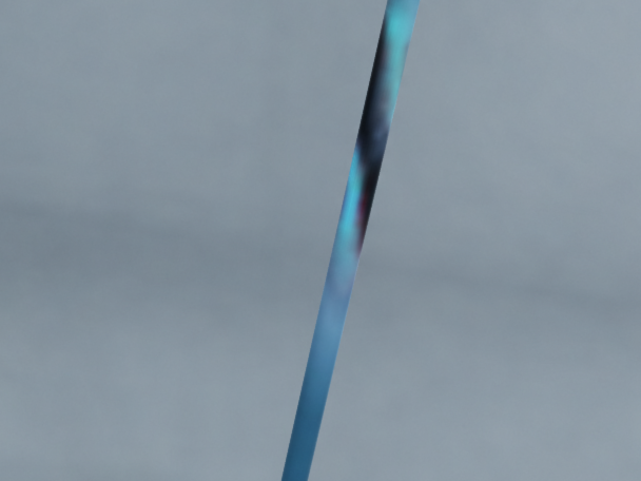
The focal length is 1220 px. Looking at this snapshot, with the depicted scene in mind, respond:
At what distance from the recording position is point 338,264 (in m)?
0.54

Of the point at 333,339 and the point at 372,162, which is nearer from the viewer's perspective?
the point at 372,162

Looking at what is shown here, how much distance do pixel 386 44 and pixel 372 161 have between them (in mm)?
51

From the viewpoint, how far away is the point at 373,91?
50.5cm

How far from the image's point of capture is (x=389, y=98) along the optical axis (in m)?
0.51

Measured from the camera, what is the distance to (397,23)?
0.49 metres

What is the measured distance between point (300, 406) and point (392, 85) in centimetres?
16.4

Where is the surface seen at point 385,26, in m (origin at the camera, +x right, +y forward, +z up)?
(0.026, 0.494, 0.086)

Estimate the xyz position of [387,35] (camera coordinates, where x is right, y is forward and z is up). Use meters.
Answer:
(0.027, 0.494, 0.083)

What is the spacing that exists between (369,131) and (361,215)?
1.53 inches

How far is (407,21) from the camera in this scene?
1.609ft

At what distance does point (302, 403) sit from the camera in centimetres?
57.4

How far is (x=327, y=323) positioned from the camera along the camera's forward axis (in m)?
0.55

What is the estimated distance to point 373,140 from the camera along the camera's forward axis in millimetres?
513

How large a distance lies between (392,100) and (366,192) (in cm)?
4.2

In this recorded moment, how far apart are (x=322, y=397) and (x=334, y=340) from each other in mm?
32

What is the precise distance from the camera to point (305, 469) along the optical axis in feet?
1.93

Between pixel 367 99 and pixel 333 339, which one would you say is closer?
pixel 367 99

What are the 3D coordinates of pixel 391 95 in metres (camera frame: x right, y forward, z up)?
(0.029, 0.504, 0.060)

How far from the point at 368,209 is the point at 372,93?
0.173 ft
